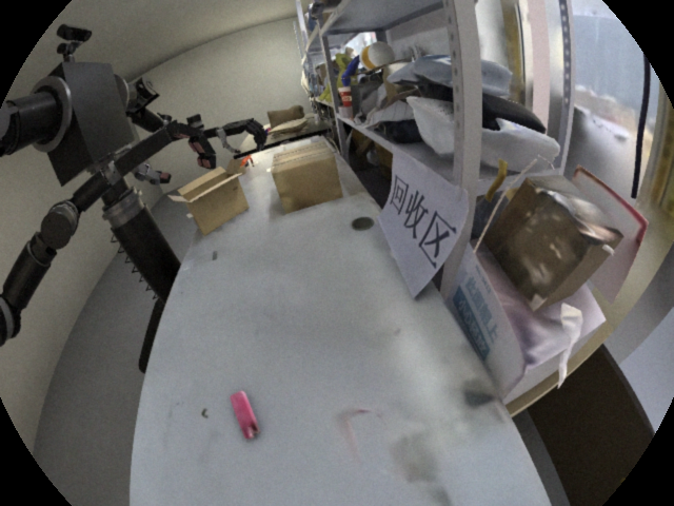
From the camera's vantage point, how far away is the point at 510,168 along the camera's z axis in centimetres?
33.6

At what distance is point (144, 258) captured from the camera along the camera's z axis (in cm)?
71.8

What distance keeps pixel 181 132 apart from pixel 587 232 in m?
0.69

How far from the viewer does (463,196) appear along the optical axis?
34.2cm

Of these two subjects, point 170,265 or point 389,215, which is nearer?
point 389,215

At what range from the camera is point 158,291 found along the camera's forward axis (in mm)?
808

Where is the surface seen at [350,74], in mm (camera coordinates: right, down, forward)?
(55, -743, 868)

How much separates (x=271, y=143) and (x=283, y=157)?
0.89 m

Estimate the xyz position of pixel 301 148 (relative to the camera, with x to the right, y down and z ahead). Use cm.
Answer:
(-12.4, -36.8, 83.0)

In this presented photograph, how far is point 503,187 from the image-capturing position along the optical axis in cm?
35.7

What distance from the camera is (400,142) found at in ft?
1.74

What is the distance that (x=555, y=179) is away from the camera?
10.57 inches

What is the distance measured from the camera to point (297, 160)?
0.70 meters

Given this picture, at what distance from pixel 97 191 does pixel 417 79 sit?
2.268 feet

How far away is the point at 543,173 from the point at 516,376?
0.37m

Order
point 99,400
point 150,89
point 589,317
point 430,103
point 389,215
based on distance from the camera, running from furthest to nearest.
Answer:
point 99,400
point 150,89
point 389,215
point 430,103
point 589,317

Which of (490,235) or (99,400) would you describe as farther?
(99,400)
